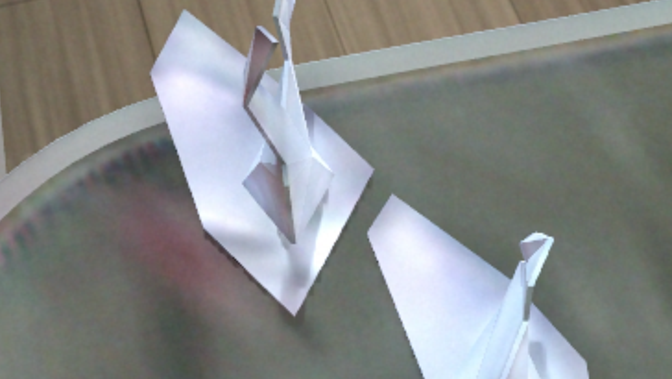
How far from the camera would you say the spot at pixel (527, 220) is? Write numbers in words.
One hundred ninety-four millimetres
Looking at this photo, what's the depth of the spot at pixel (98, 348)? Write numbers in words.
One hundred eighty-four millimetres
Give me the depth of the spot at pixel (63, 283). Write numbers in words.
One hundred ninety millimetres
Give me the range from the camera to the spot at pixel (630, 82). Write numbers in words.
Two hundred seven millimetres
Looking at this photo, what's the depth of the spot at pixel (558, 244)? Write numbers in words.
One hundred ninety-two millimetres
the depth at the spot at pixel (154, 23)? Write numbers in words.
One thousand one hundred eighty-three millimetres
